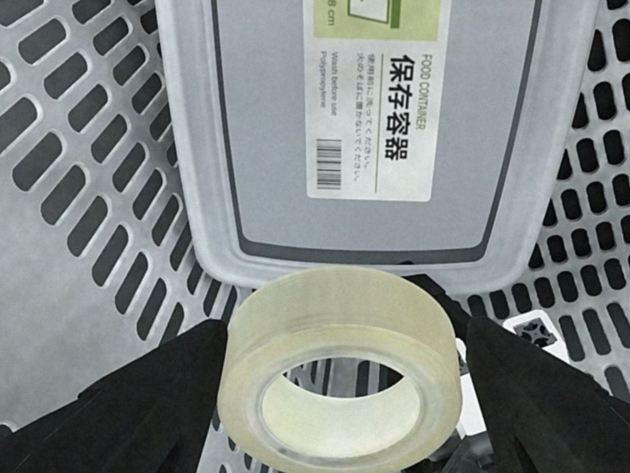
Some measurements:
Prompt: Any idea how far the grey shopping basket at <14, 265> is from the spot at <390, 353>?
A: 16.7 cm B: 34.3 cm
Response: A

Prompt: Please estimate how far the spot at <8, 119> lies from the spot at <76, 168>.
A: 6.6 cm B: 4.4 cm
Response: B

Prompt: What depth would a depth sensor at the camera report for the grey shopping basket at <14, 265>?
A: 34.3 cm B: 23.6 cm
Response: B

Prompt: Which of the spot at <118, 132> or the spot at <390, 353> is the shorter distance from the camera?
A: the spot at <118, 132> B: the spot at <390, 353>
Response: B

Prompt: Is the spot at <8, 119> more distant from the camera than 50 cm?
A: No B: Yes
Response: A

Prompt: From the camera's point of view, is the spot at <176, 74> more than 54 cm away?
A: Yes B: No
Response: B

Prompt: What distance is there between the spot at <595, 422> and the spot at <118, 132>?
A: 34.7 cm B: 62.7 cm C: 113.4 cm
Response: A

